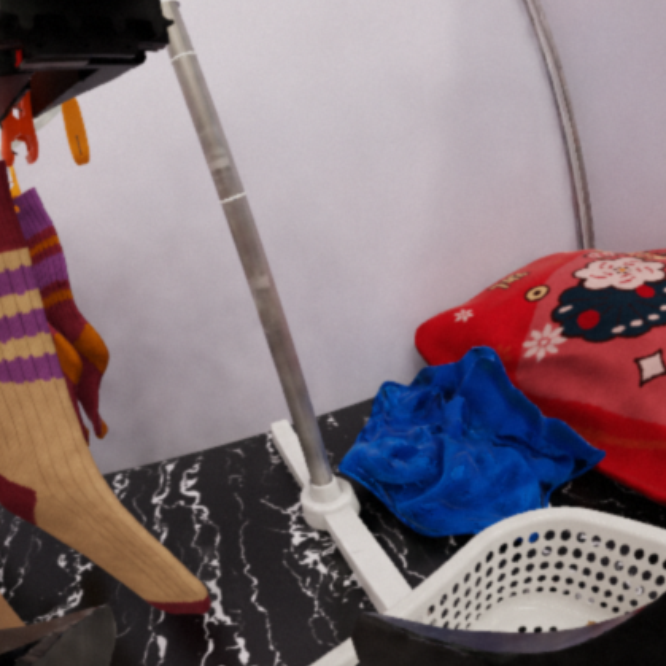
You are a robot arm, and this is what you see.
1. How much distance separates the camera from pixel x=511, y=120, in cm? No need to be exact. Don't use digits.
Sixty-seven centimetres.
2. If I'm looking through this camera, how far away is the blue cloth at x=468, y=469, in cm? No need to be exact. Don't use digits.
Thirty-nine centimetres.
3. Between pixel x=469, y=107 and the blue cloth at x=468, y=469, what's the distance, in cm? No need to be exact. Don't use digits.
Fifty-five centimetres.
